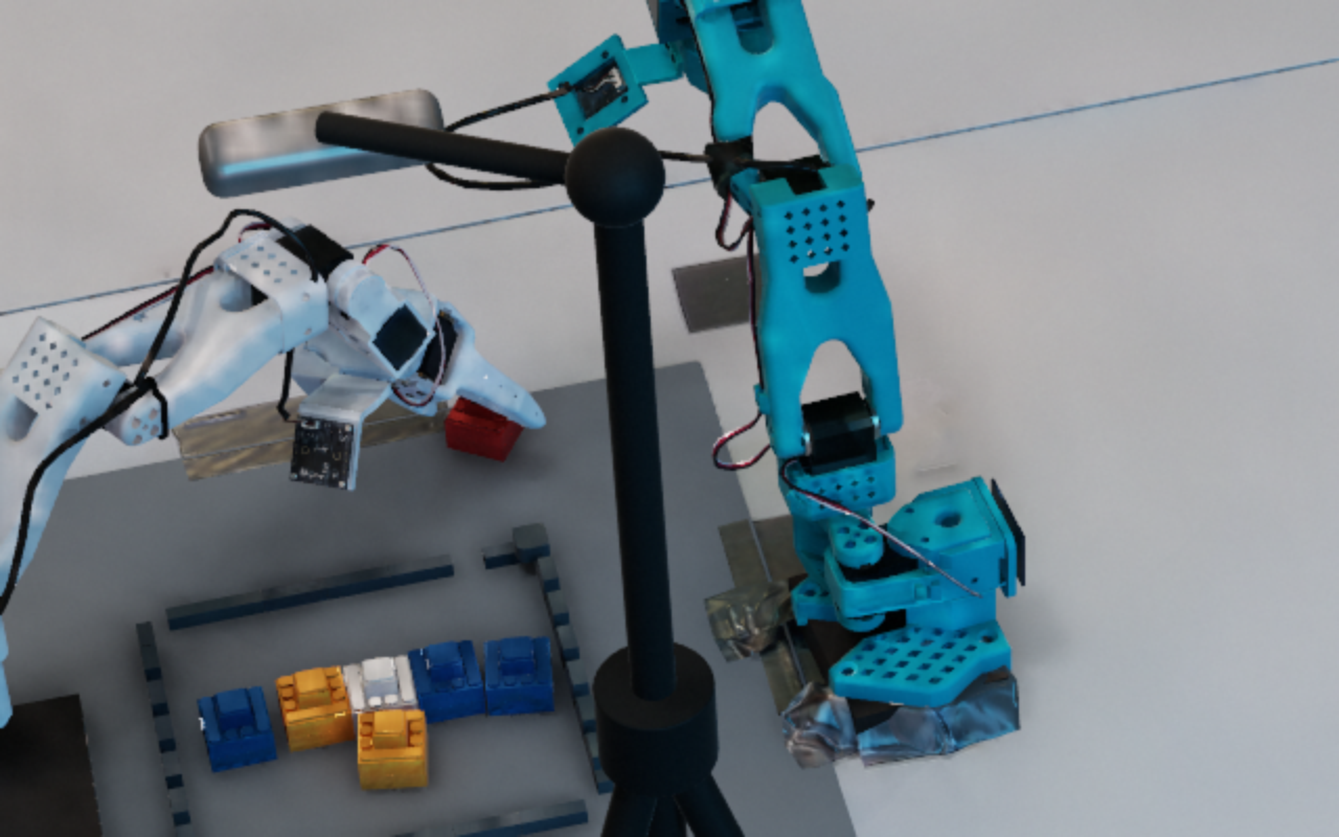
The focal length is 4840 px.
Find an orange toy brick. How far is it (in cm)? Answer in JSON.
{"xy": [319, 720], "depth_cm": 232.2}
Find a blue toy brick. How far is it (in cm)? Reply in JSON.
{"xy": [532, 666], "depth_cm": 233.2}
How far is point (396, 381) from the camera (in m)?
2.391
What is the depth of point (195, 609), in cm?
239.4
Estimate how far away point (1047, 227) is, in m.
2.583
